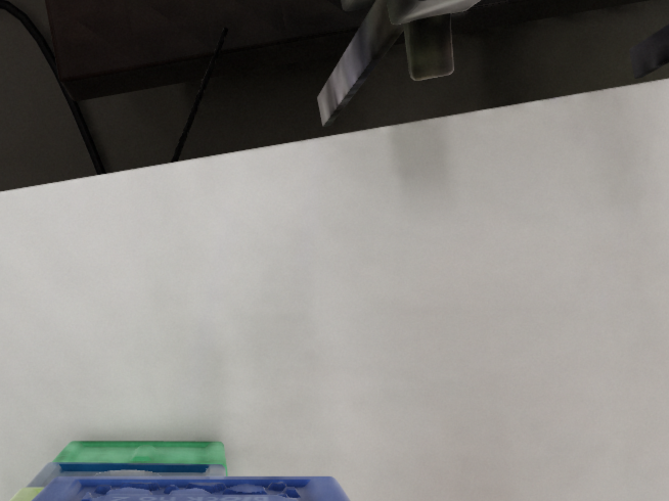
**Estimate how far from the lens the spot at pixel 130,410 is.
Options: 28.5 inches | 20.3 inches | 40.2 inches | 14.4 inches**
14.4 inches

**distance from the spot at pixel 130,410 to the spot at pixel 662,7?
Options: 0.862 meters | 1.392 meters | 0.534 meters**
0.862 meters

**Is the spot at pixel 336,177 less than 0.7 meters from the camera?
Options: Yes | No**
Yes

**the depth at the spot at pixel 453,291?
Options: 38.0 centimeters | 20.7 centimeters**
38.0 centimeters

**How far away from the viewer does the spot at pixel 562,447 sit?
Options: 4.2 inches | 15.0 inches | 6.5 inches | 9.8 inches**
15.0 inches

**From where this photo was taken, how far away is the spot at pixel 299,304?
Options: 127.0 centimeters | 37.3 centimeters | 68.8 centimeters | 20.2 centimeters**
37.3 centimeters

